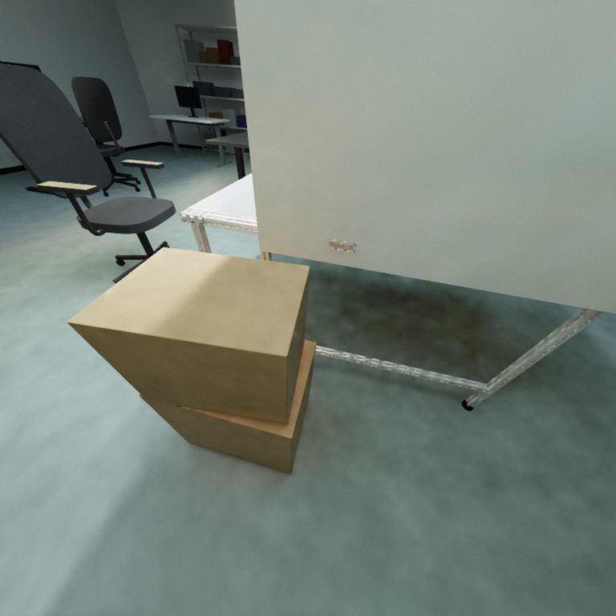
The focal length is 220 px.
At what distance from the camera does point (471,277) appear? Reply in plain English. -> I'd estimate 63.7 centimetres.
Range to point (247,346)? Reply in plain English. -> Looks like 37.3 centimetres.
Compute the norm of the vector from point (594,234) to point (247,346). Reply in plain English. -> Looks like 80.7 centimetres.
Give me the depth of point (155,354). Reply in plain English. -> The depth is 42.1 centimetres.
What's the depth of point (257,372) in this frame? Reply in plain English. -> The camera is 41.3 centimetres from point (257,372).
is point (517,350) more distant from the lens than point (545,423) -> yes
